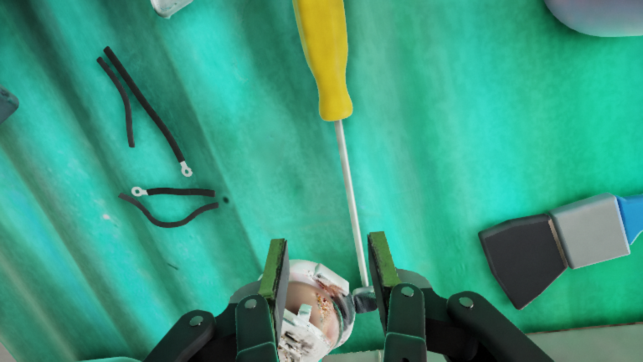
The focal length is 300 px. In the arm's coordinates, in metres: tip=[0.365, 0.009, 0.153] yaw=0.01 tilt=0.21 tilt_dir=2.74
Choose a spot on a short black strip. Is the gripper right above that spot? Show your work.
Short black strip: pixel (126, 111)
Where the gripper would land: (346, 190)
Error right in the picture ≈ -0.174 m
Error up in the picture ≈ 0.074 m
Picture right, in the arm's axes = (cos(yaw), sin(yaw)) = (cos(0.01), sin(0.01)) = (1.000, 0.010)
Picture up, in the arm's axes = (-sin(yaw), cos(yaw)) = (-0.010, 1.000)
Move = error right * picture right + error up * picture up = -0.174 * (1.000, 0.010) + 0.074 * (-0.010, 1.000) = (-0.175, 0.072) m
New position = tip + move = (0.365, 0.009) + (-0.175, 0.072) = (0.190, 0.081) m
Length of the move = sqrt((-0.175)^2 + 0.072^2) = 0.189 m
Lined up (within 0.02 m)? 0.189 >= 0.02, so no
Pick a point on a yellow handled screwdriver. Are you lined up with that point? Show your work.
Yellow handled screwdriver: pixel (319, 50)
Where the gripper would land: (346, 190)
Error right in the picture ≈ -0.007 m
Error up in the picture ≈ 0.101 m
Picture right, in the arm's axes = (cos(yaw), sin(yaw)) = (cos(0.01), sin(0.01)) = (1.000, 0.010)
Picture up, in the arm's axes = (-sin(yaw), cos(yaw)) = (-0.010, 1.000)
Move = error right * picture right + error up * picture up = -0.007 * (1.000, 0.010) + 0.101 * (-0.010, 1.000) = (-0.008, 0.101) m
New position = tip + move = (0.365, 0.009) + (-0.008, 0.101) = (0.357, 0.110) m
Length of the move = sqrt((-0.008)^2 + 0.101^2) = 0.101 m
Lined up (within 0.02 m)? 0.101 >= 0.02, so no
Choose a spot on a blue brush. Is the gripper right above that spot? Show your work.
Blue brush: pixel (608, 234)
Where the gripper would land: (346, 190)
Error right in the picture ≈ 0.174 m
Error up in the picture ≈ -0.029 m
Picture right, in the arm's axes = (cos(yaw), sin(yaw)) = (cos(0.01), sin(0.01)) = (1.000, 0.010)
Picture up, in the arm's axes = (-sin(yaw), cos(yaw)) = (-0.010, 1.000)
Move = error right * picture right + error up * picture up = 0.174 * (1.000, 0.010) + (-0.029) * (-0.010, 1.000) = (0.174, -0.027) m
New position = tip + move = (0.365, 0.009) + (0.174, -0.027) = (0.539, -0.018) m
Length of the move = sqrt(0.174^2 + (-0.027)^2) = 0.176 m
Lined up (within 0.02 m)? 0.176 >= 0.02, so no
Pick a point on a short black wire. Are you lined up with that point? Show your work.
Short black wire: pixel (172, 192)
Where the gripper would land: (346, 190)
Error right in the picture ≈ -0.152 m
Error up in the picture ≈ 0.003 m
Picture right, in the arm's axes = (cos(yaw), sin(yaw)) = (cos(0.01), sin(0.01)) = (1.000, 0.010)
Picture up, in the arm's axes = (-sin(yaw), cos(yaw)) = (-0.010, 1.000)
Move = error right * picture right + error up * picture up = -0.152 * (1.000, 0.010) + 0.003 * (-0.010, 1.000) = (-0.152, 0.001) m
New position = tip + move = (0.365, 0.009) + (-0.152, 0.001) = (0.213, 0.010) m
Length of the move = sqrt((-0.152)^2 + 0.001^2) = 0.152 m
Lined up (within 0.02 m)? 0.152 >= 0.02, so no
